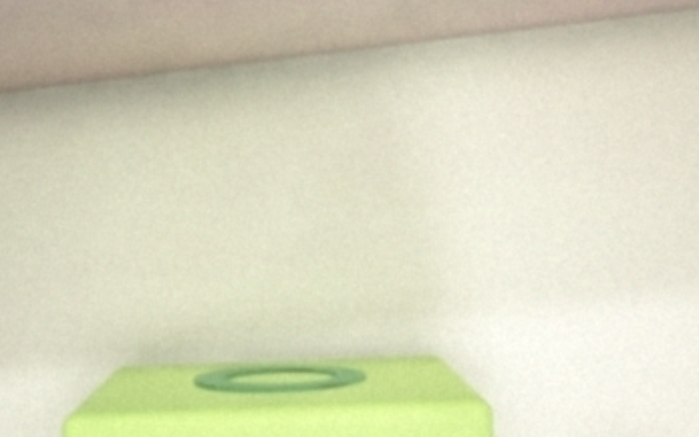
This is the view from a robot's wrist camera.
Measured from the camera, the surface at column 563, row 11 is 11.4 centimeters away.
The surface at column 45, row 47 lies at roughly 9.8 centimeters from the camera.
The surface at column 89, row 220 lies at a distance from the surface at column 220, row 375 of about 2.3 centimeters.
The distance between the lens and the surface at column 246, row 395 is 10.0 centimeters.
The distance from the camera to the surface at column 252, row 200 is 12.3 centimeters.
The surface at column 599, row 327 sits 12.4 centimeters from the camera.
The surface at column 89, row 220 lies at roughly 12.2 centimeters from the camera.
The surface at column 246, row 395 and the surface at column 599, row 327 are 4.0 centimeters apart.
